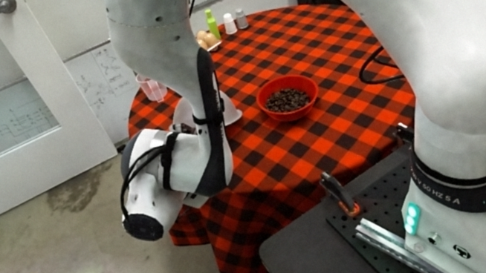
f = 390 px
the red bowl at (308, 87)_width - 15.8 cm
